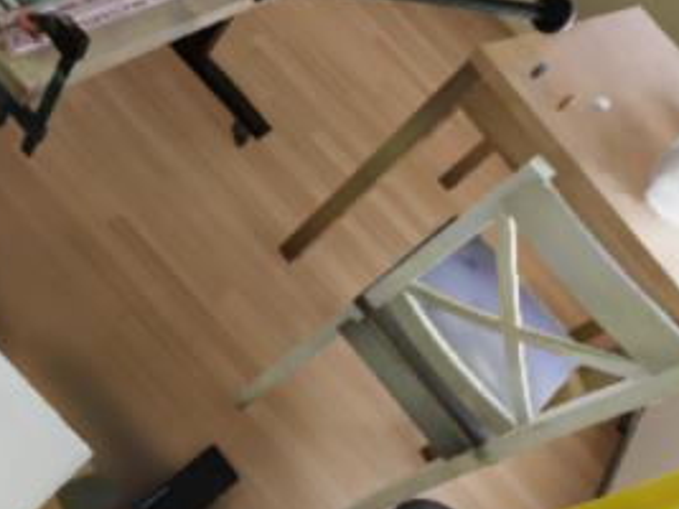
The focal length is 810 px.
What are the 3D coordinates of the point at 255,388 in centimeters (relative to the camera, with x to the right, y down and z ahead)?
(-18.0, 28.3, 171.6)

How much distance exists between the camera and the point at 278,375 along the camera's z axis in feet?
5.496

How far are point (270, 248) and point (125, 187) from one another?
40.6 cm

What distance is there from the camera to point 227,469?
5.338ft

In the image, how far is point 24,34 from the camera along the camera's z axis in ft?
3.001

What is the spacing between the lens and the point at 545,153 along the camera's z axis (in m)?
1.637

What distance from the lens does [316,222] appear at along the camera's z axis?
78.67 inches

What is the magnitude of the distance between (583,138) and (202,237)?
0.851 meters

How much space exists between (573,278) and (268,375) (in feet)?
2.334

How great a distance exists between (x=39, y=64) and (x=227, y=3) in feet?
1.251

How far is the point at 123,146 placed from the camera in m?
1.969

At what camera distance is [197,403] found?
1702 mm

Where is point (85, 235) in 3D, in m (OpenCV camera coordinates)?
(-0.568, -0.044, 1.757)

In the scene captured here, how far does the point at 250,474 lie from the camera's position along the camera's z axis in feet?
5.543

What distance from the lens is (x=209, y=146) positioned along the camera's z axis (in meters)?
2.153

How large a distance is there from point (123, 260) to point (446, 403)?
774 mm

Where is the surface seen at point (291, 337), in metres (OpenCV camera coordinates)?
(-0.120, 0.199, 1.963)
